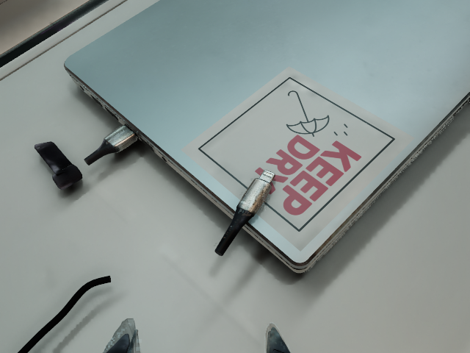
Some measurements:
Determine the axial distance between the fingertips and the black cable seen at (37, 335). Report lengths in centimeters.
About 6.6 centimeters.
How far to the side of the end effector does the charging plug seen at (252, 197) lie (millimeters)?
Approximately 16 millimeters to the right.
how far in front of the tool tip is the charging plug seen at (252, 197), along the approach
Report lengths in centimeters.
Looks like 10.4 centimeters.
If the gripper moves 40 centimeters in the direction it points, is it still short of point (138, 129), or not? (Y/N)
N
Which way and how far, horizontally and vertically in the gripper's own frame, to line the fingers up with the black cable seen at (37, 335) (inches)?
It's 3.3 inches to the left and 2.4 inches down.
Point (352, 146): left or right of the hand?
Right for point (352, 146).
